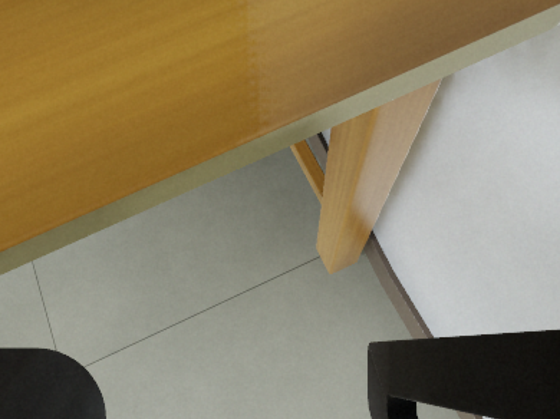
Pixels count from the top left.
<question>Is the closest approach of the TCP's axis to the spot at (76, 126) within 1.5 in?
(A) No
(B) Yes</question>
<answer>A</answer>
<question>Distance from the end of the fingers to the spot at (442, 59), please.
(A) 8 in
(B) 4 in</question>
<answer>A</answer>
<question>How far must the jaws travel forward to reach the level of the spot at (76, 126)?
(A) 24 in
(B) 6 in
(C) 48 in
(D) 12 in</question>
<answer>B</answer>
